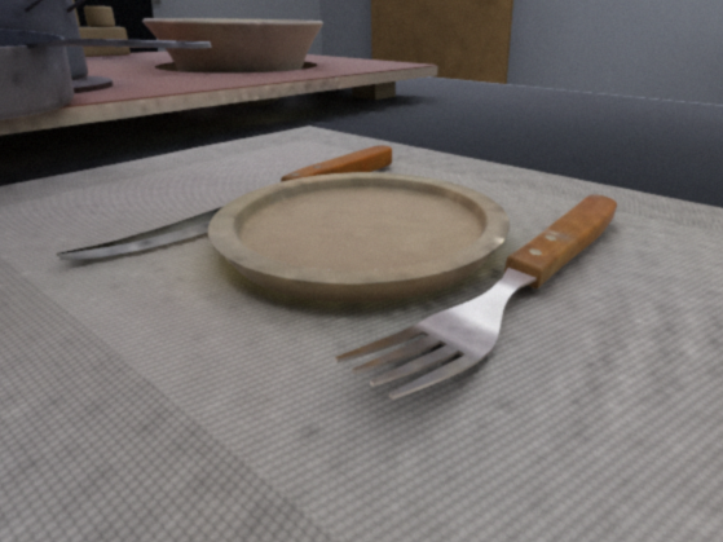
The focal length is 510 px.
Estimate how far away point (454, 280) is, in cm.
19.1
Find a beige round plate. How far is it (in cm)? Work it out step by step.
Pixel: (300, 254)
Opposite edges: (208, 237), (505, 237)
Apparent size = 505 - 208 = 297 px
Physical size ~ 11.9 cm
Depth = focal length * physical size / apparent size = 510 * 11.9 / 297 = 20.4 cm
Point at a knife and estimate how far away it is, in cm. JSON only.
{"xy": [193, 225], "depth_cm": 23.8}
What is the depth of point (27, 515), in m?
0.105
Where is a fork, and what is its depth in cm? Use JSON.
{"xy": [466, 336], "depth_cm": 15.9}
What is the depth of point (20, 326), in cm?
16.8
